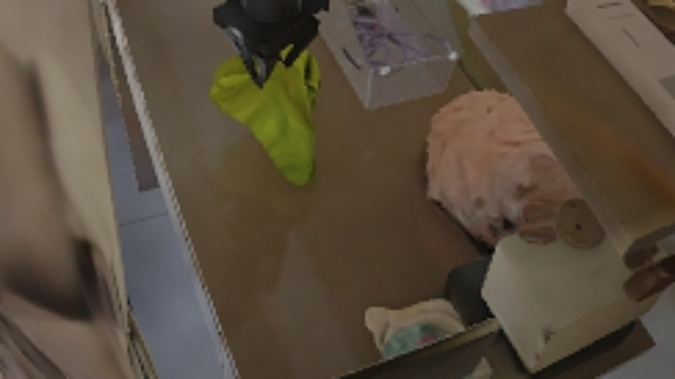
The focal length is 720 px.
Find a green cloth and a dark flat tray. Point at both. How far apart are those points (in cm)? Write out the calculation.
Green cloth: at (269, 114), depth: about 75.0 cm
Dark flat tray: at (502, 366), depth: about 62.2 cm
Offset across the image: about 32.0 cm
Depth offset = 75.0 - 62.2 = 12.8 cm
Total distance = sqrt(offset across the image^2 + depth offset^2) = sqrt(32.0^2 + 12.8^2) = 34.5 cm
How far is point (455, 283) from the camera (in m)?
0.68
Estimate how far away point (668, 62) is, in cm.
46.8
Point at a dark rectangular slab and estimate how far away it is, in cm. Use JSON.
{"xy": [441, 355], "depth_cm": 40.7}
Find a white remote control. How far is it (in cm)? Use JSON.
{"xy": [637, 62], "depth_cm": 46.3}
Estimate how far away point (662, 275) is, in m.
0.55
